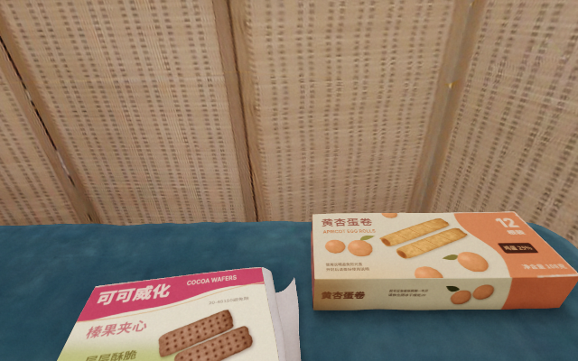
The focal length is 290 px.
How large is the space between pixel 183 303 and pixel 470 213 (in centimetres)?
30.7

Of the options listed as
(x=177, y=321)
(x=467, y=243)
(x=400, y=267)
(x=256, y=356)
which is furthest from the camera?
(x=467, y=243)

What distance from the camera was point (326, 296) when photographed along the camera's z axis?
26.7cm

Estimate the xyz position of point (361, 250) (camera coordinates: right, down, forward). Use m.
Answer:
(0.070, 0.067, 0.281)

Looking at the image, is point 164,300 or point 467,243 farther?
point 467,243

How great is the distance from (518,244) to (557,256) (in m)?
0.03

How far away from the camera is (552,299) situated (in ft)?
0.87

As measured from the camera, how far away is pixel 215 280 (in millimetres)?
261

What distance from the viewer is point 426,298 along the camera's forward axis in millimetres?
265

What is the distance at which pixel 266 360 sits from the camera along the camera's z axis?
203 millimetres

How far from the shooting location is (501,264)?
26.1 cm

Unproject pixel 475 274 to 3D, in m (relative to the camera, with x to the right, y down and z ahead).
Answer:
(0.162, 0.082, 0.254)

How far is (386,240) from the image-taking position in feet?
0.95

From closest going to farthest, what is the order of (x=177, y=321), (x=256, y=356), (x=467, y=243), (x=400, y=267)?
(x=256, y=356), (x=177, y=321), (x=400, y=267), (x=467, y=243)

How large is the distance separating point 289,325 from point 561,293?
0.25m

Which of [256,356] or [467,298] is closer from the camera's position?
[256,356]

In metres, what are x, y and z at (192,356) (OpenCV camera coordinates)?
(-0.068, 0.124, 0.206)

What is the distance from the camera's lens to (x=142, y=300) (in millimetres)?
245

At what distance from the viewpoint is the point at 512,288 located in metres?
0.26

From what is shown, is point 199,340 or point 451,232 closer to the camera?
point 199,340

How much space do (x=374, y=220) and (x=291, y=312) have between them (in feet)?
0.42

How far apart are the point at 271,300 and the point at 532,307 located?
24.3 centimetres

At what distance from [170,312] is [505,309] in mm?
300
